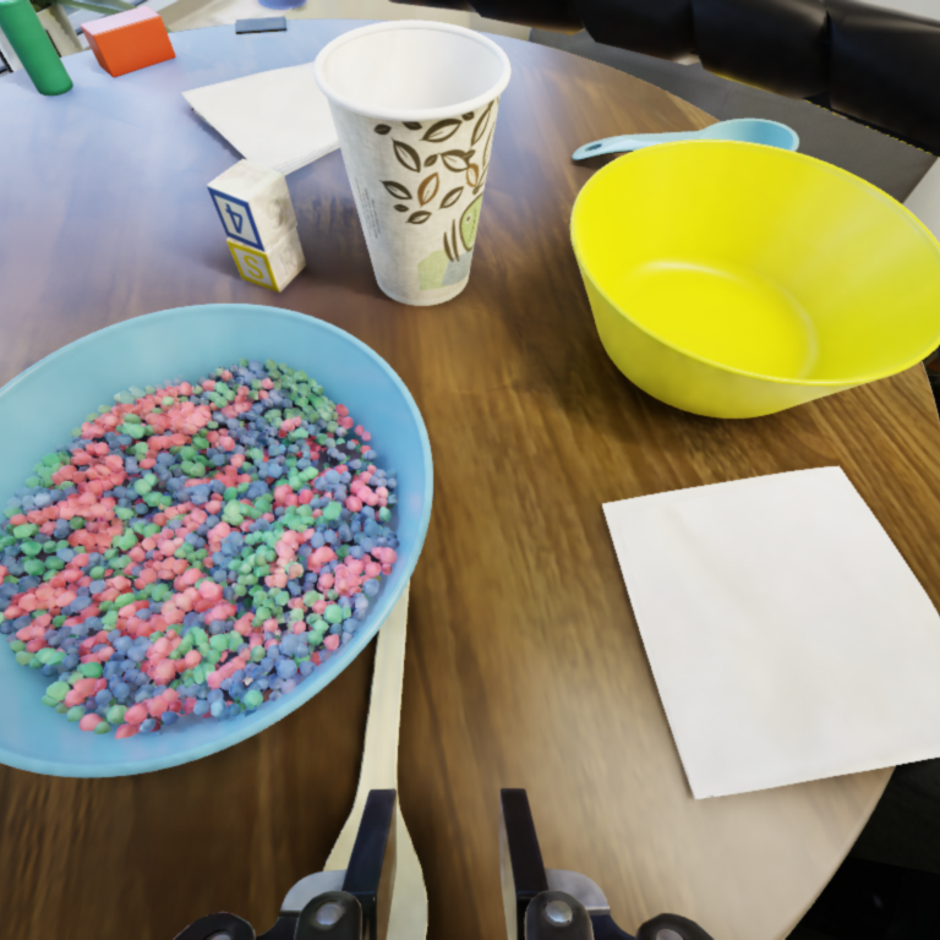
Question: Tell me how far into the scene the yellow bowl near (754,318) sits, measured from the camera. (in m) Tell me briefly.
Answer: Somewhere near 0.313 meters.

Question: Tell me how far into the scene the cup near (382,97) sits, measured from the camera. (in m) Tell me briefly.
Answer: Somewhere near 0.281 meters.

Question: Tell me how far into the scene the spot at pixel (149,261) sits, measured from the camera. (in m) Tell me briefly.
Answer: Somewhere near 0.343 meters.

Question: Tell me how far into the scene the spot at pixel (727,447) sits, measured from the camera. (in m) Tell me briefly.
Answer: Somewhere near 0.272 meters.

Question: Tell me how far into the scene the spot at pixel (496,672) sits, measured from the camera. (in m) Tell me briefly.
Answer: Somewhere near 0.216 meters.

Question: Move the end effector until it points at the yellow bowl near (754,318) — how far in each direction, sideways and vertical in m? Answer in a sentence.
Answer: It needs 0.178 meters to the right and 0.183 meters up.

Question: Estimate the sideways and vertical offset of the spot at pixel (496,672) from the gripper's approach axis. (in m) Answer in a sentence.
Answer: The sideways and vertical offset from the gripper's axis to the spot at pixel (496,672) is 0.019 meters to the right and 0.012 meters up.

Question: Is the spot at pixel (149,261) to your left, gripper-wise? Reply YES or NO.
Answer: YES

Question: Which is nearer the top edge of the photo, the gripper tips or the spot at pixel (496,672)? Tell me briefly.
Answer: The spot at pixel (496,672) is nearer the top of the photo than the gripper tips.

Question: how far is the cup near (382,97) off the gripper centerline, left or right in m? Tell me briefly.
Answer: Roughly 0.036 meters to the left.

